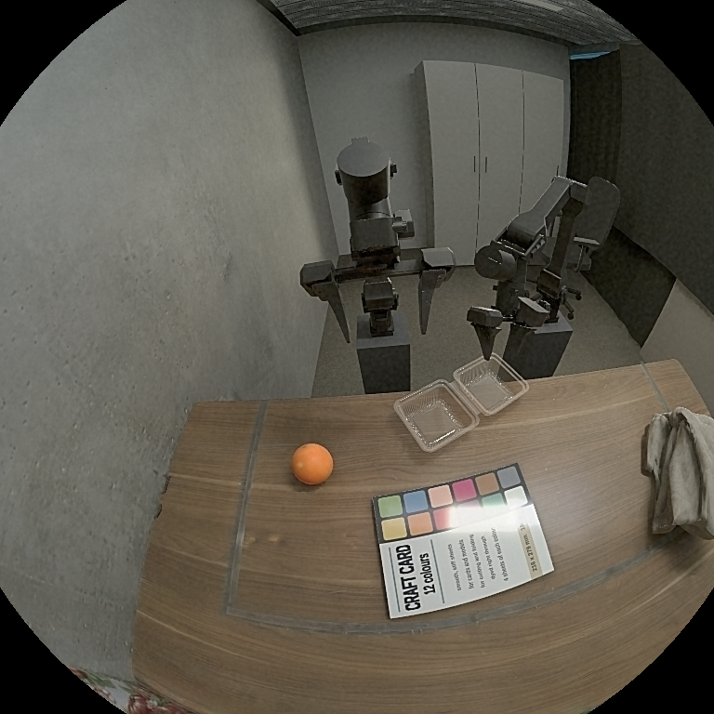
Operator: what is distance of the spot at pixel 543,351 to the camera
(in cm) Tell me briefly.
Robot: 75.6 cm, roughly.
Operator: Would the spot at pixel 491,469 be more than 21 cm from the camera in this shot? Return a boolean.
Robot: True
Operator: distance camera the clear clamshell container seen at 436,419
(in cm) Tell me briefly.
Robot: That's 57.5 cm.
